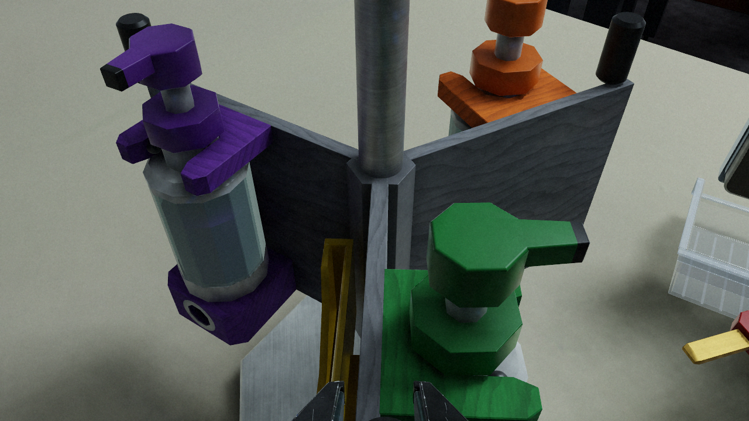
<question>Please check if the fingers are aligned to the spot at (407,0) within 29 mm. Reply YES or NO.</question>
<answer>NO</answer>
<question>Please check if the fingers are aligned to the pump bottle located at (224,251) within 40 mm. Reply YES or NO.</question>
<answer>NO</answer>
<question>Tell me how far the end effector's fingertips are from the spot at (326,133).</question>
<answer>about 414 mm</answer>
